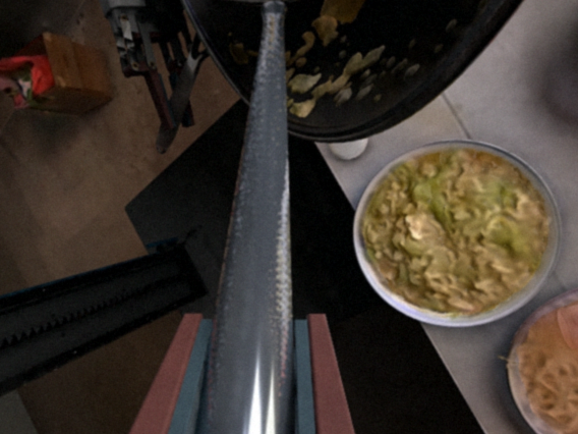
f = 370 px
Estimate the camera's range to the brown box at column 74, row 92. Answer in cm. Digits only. 144
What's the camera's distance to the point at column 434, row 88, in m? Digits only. 0.16
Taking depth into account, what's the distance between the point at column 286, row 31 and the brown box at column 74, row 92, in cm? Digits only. 141
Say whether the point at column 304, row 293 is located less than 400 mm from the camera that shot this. nope
